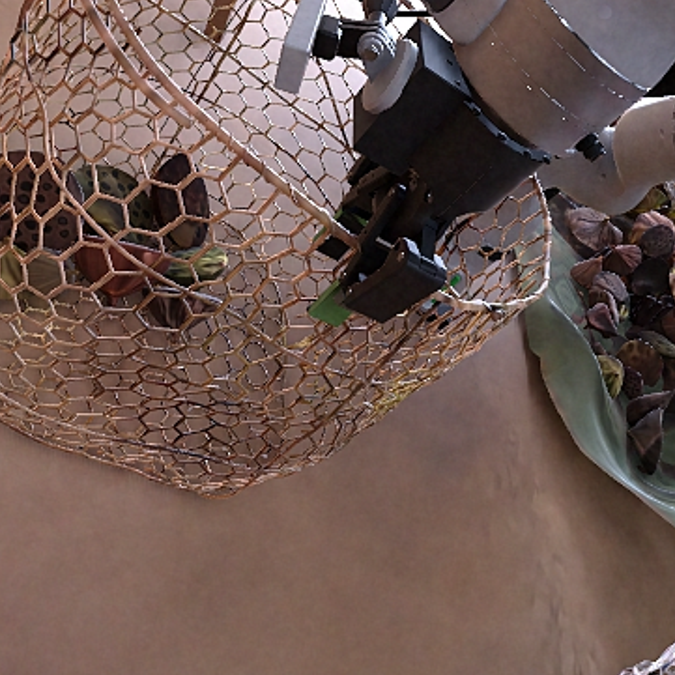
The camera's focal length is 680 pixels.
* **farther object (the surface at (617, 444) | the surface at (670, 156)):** the surface at (617, 444)
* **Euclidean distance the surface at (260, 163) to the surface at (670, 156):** 2 feet
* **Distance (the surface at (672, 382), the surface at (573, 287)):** 1 foot
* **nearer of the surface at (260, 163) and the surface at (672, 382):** the surface at (260, 163)
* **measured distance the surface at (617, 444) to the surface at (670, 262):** 2 feet
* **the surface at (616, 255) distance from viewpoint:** 5 feet
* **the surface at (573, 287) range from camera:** 5 feet
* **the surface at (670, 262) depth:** 5 feet
